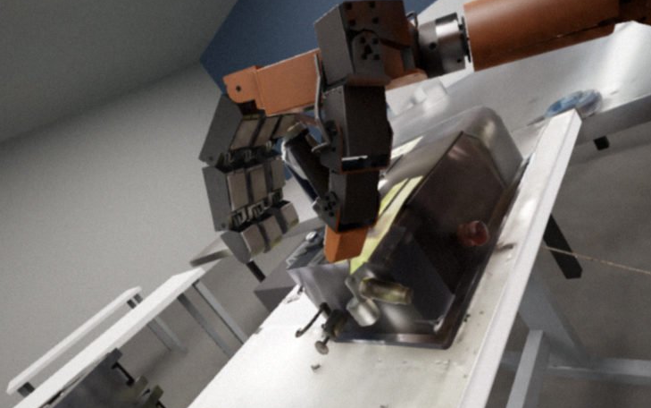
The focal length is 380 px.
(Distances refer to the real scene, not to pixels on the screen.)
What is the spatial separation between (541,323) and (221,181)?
105.8cm

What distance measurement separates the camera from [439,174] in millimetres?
568

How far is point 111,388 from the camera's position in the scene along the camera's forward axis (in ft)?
0.715

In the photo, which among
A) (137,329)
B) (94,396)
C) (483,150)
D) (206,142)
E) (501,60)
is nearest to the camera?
(94,396)

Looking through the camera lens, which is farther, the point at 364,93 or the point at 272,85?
the point at 272,85

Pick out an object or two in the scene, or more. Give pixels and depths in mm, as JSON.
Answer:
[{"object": "reddish-brown knob", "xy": [475, 231], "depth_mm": 495}]

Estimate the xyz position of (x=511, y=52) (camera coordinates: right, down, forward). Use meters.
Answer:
(0.131, -0.107, 0.264)

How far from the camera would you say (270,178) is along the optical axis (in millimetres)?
411

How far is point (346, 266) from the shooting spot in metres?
0.476

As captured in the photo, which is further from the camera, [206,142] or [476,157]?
[476,157]

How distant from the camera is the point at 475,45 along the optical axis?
264 mm

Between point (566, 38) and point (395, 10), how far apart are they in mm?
120

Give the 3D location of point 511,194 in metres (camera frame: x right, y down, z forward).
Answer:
(0.317, -0.016, 0.638)

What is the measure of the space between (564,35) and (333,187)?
0.185 meters

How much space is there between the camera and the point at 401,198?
0.530m

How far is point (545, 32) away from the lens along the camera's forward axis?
25.0cm

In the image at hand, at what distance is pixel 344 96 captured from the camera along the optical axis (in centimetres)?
22.7

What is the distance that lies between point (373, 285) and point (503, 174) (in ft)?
1.206
